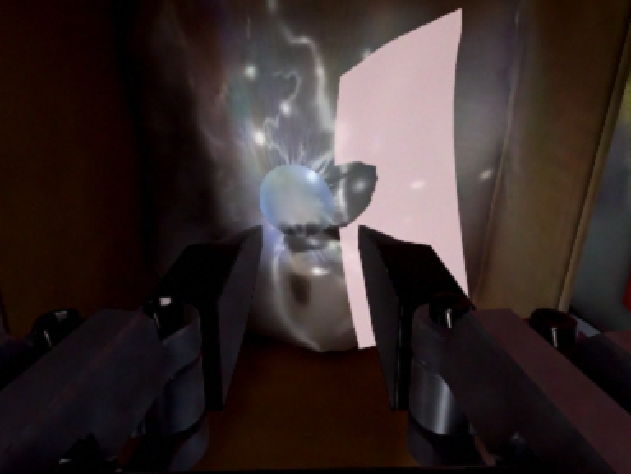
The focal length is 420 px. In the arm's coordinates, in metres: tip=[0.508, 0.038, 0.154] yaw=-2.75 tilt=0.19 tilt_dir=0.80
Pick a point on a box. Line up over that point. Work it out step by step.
Box: pixel (51, 28)
Going straight down, the gripper lands at: (362, 119)
Error right in the picture: about -0.244 m
Error up in the picture: about 0.068 m
Picture right, in the arm's axes = (cos(yaw), sin(yaw)) = (cos(-2.75), sin(-2.75)) = (-0.924, -0.382)
Picture up, in the arm's axes = (-sin(yaw), cos(yaw)) = (0.382, -0.924)
Move = error right * picture right + error up * picture up = -0.244 * (-0.924, -0.382) + 0.068 * (0.382, -0.924) = (0.251, 0.030) m
Goal = tip + move = (0.508, 0.038) + (0.251, 0.030) = (0.759, 0.068) m
Length of the move = sqrt(0.251^2 + 0.030^2) = 0.253 m
Lined up to begin with (within 0.02 m)? 0.253 >= 0.02, so no
